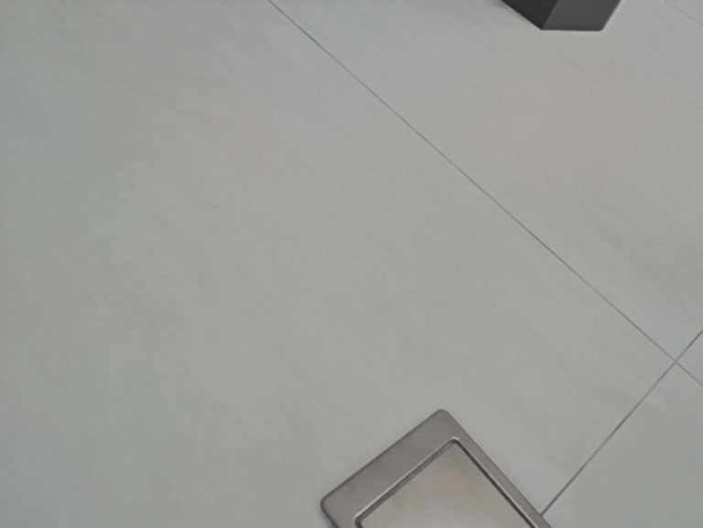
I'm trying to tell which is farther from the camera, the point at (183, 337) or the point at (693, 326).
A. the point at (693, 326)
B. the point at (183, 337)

A

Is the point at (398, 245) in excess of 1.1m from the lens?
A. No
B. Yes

A

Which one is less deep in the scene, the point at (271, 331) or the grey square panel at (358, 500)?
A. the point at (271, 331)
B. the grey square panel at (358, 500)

B

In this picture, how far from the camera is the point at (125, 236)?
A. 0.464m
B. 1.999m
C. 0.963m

A

